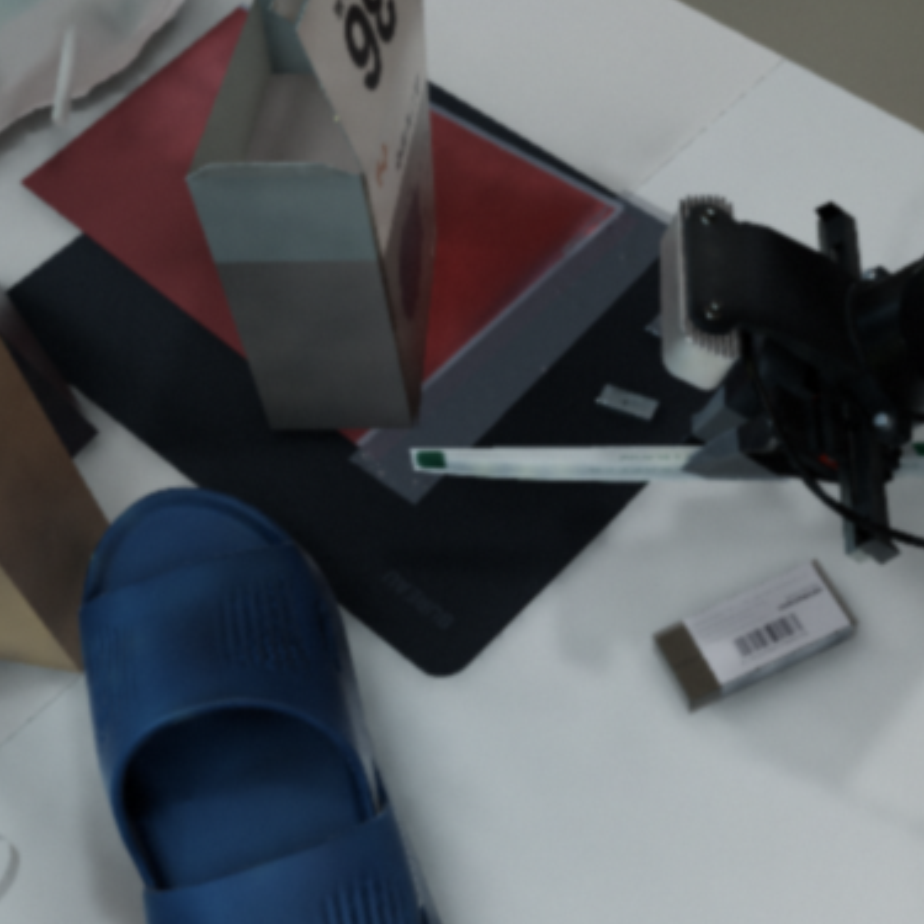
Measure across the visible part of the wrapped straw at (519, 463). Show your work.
True size ≈ 12.1 cm
Edges: (414, 463), (681, 463)
Apparent size = 681 - 414 = 267 px
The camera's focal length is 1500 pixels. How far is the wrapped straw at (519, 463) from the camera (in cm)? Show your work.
Depth = focal length · true size / apparent size = 1500 · 12.1 / 267 = 68.0 cm
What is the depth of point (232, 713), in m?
0.661
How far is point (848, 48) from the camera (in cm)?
199.8
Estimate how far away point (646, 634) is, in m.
0.716
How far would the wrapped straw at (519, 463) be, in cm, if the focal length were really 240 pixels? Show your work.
Depth = focal length · true size / apparent size = 240 · 12.1 / 267 = 10.9 cm
